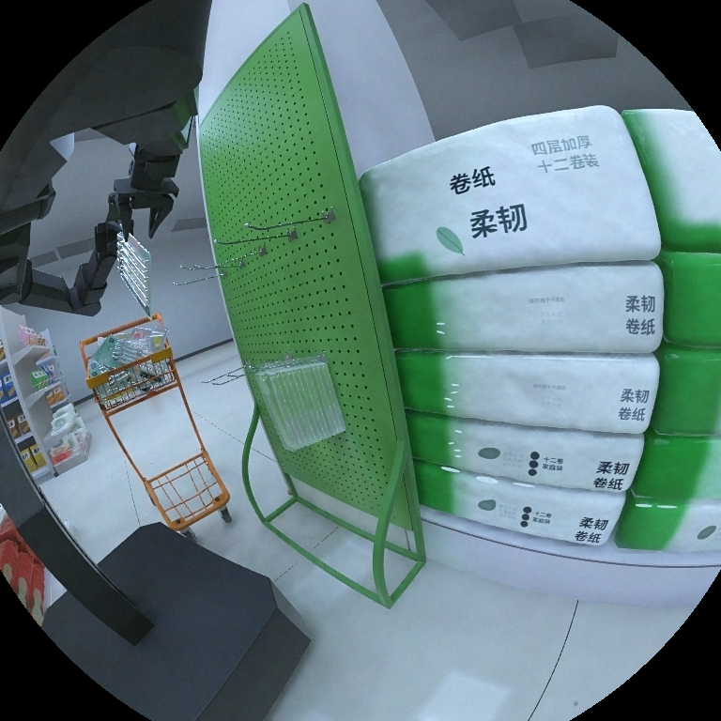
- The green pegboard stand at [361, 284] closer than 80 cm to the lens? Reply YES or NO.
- YES
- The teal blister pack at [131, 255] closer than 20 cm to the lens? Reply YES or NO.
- NO
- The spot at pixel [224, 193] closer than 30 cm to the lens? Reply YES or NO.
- NO
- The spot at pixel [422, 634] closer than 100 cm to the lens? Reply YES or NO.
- YES
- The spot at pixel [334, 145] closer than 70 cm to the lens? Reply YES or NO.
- YES
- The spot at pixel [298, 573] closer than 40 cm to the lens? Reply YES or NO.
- NO
